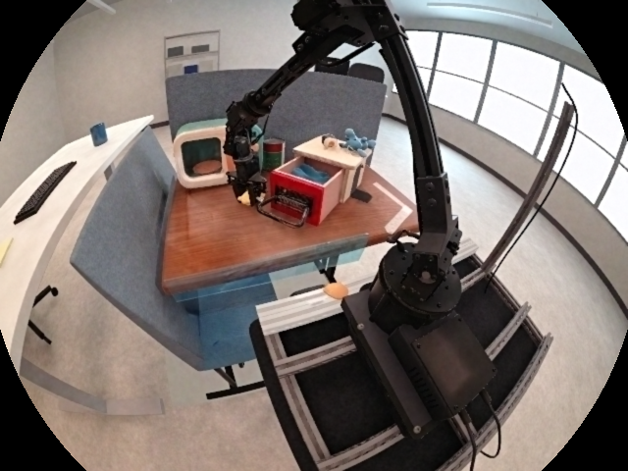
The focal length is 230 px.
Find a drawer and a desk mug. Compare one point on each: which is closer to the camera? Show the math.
Drawer: at (319, 197), depth ≈ 39.3 cm
Desk mug: at (98, 137), depth ≈ 60.8 cm
Comparison: 39.3 < 60.8
Answer: drawer
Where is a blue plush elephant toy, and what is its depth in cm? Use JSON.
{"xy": [354, 141], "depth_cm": 47.8}
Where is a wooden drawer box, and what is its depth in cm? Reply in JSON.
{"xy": [316, 149], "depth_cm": 48.4}
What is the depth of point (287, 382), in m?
0.231
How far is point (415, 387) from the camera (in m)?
0.186
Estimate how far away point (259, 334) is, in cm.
28.9
